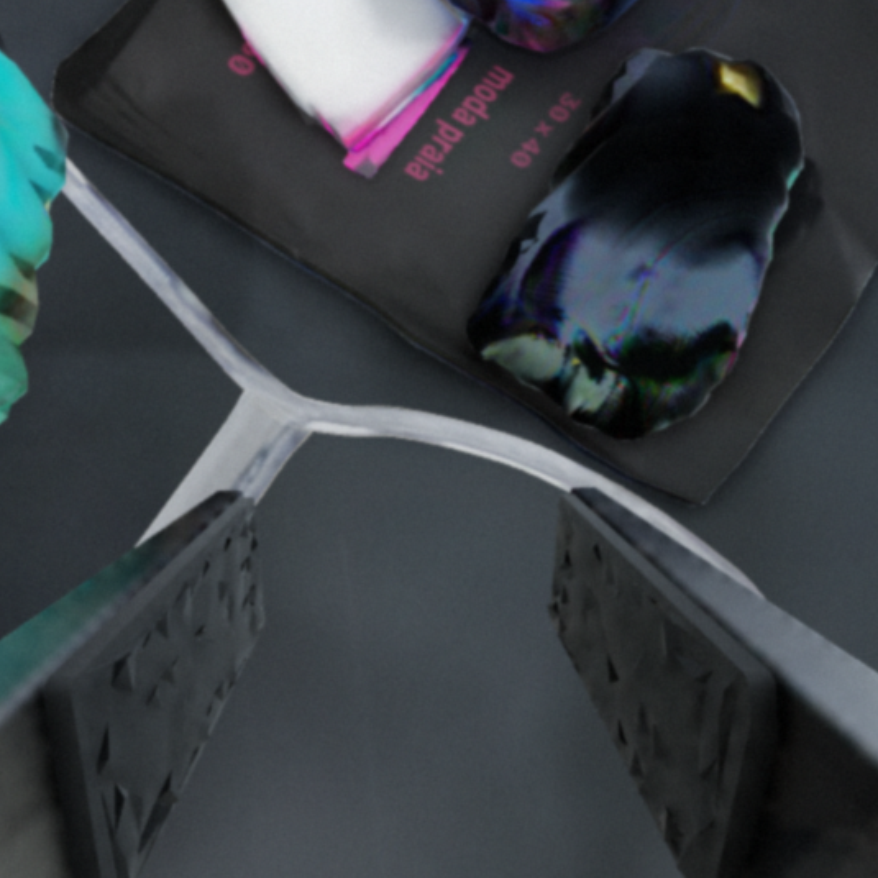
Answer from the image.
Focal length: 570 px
What width must the gripper clear to close on the glossy black garment at pixel (626, 358)?
Answer:
The true width of the glossy black garment at pixel (626, 358) is 4.6 in.
What is the true 3D distance from the clear plastic hanger at pixel (260, 448) to the glossy black garment at pixel (626, 358)?
Answer:
distance from the clear plastic hanger at pixel (260, 448) to the glossy black garment at pixel (626, 358) is roughly 6.9 in
Give me the longest visible dimension of the glossy black garment at pixel (626, 358).
Answer:
The span of the glossy black garment at pixel (626, 358) along its longest direction is 7.7 in.
